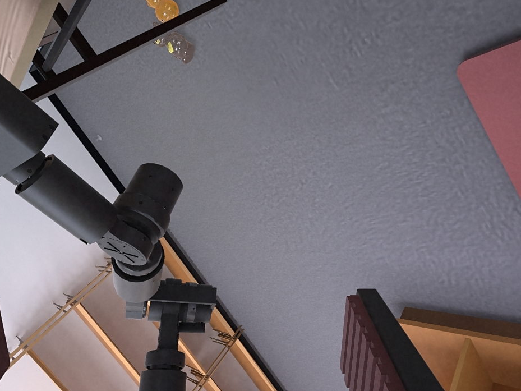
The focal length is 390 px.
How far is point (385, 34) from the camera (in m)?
0.952
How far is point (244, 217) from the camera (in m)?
1.808
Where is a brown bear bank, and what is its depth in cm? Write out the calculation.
Position in the image: (184, 49)
Endpoints: (170, 53), (182, 35)
Apparent span = sqrt((182 - 170)**2 + (53 - 35)**2) = 22 px
Physical span ~ 7.9 cm
Distance = focal length * physical span / apparent span = 390 * 7.9 / 22 = 140.0 cm
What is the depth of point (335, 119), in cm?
118.5
